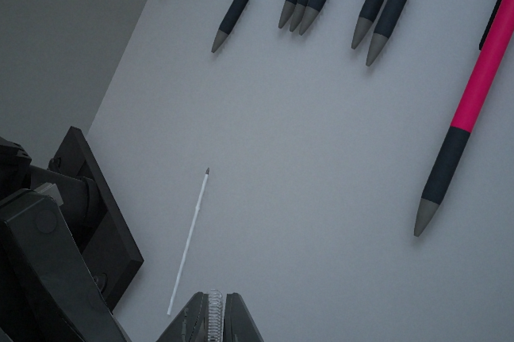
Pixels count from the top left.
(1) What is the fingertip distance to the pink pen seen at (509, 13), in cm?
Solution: 21.8
